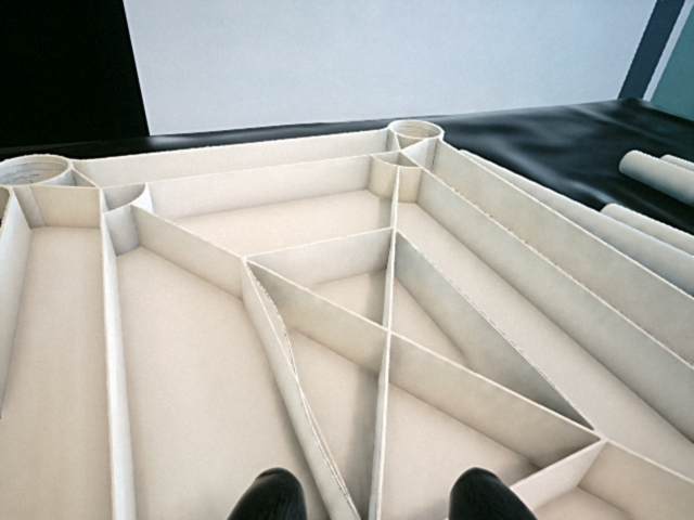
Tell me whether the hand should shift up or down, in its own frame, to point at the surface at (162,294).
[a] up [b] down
[b] down
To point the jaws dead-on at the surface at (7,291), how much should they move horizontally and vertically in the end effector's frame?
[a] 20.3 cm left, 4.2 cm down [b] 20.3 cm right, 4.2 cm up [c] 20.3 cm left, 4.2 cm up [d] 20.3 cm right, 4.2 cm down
[a] 20.3 cm left, 4.2 cm down
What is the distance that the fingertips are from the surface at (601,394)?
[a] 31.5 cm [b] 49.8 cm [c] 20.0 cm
[c] 20.0 cm
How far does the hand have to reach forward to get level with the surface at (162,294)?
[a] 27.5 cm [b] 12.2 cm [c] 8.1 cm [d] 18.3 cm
[d] 18.3 cm
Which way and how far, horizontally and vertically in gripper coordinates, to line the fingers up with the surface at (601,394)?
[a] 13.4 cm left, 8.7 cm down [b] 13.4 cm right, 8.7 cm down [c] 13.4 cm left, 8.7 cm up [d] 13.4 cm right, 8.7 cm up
[b] 13.4 cm right, 8.7 cm down
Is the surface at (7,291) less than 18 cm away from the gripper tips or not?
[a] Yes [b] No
[b] No
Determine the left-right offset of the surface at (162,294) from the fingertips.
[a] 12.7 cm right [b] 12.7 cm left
[b] 12.7 cm left
